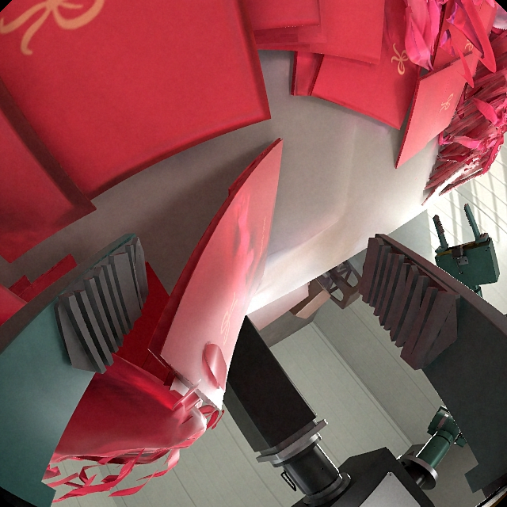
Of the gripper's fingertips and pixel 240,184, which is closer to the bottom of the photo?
The gripper's fingertips are nearer the bottom of the photo than pixel 240,184.
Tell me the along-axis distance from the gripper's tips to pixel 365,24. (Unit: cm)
Along where the gripper points, the separation between its tips and pixel 365,24 is 7 centimetres.
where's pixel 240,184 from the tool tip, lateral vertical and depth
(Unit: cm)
The move that takes the tool tip to pixel 240,184, in its own frame, is 1 centimetre left, 2 centimetres up and 4 centimetres forward.
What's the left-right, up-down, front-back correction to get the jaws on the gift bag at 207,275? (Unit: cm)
The end effector reaches the gift bag at 207,275 with its fingertips after moving 2 centimetres left, 1 centimetre down and 1 centimetre forward.
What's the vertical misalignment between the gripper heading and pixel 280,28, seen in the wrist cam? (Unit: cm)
Looking through the wrist camera, the vertical separation between the gripper's forward line and pixel 280,28 is 9 centimetres up.
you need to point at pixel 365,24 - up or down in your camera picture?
The gripper, to aim squarely at pixel 365,24, must move in the image up.
